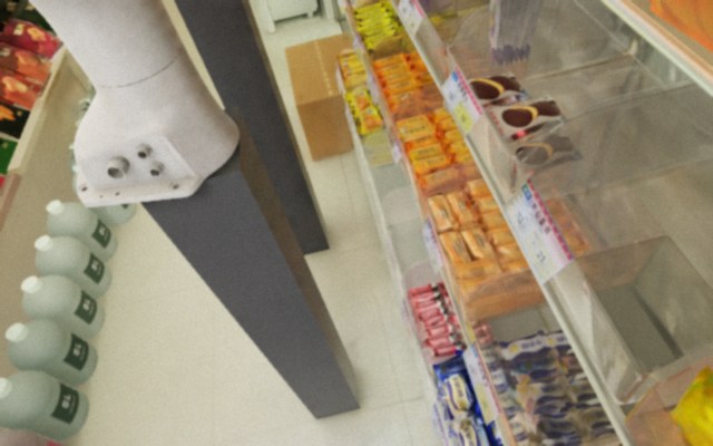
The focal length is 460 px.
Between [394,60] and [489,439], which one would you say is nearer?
[489,439]

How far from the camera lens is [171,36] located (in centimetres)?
49.9

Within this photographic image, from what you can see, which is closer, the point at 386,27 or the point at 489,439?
the point at 489,439

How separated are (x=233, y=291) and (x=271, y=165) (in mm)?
686

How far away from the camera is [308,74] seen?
6.590 feet

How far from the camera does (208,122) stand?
57.2cm

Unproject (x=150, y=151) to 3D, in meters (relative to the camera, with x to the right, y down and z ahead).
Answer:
(-0.245, -0.085, 0.545)

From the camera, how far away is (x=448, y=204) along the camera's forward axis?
87.4cm

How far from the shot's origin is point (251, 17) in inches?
44.37

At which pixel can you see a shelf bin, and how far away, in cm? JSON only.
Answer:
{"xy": [436, 185], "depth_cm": 88.2}

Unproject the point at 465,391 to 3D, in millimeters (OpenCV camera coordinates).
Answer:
(206, 320, 868)

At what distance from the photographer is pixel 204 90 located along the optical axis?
1.856 ft

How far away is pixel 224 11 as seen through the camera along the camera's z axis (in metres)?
1.040

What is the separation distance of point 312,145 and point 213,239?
142.4 centimetres

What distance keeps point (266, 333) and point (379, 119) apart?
77.5 centimetres

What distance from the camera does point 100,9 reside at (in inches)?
16.79

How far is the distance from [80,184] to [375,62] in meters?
0.802

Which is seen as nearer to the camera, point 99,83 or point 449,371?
point 99,83
